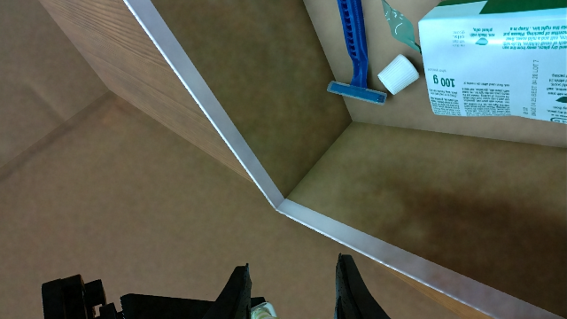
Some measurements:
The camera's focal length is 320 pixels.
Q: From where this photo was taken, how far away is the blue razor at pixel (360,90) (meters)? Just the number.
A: 0.22
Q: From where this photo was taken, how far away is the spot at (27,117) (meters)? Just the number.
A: 0.78
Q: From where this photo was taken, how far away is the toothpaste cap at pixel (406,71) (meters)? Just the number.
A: 0.18
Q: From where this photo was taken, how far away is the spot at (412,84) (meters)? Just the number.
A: 0.21
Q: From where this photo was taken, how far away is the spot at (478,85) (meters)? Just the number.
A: 0.15
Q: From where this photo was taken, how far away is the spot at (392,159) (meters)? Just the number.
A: 0.22
